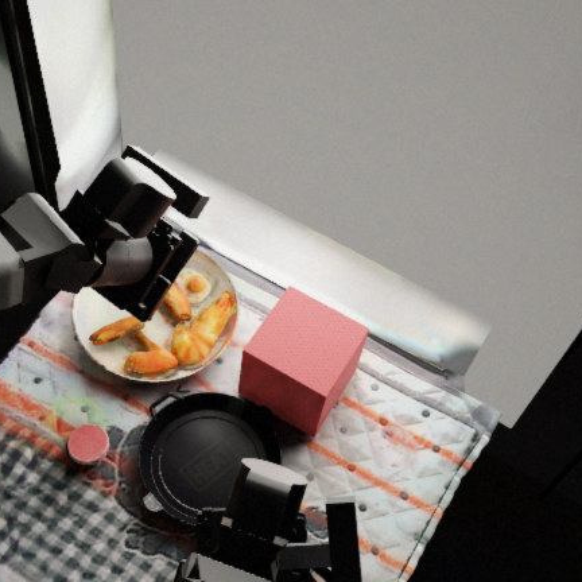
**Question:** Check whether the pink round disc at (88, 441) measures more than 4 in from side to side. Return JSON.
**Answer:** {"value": false}

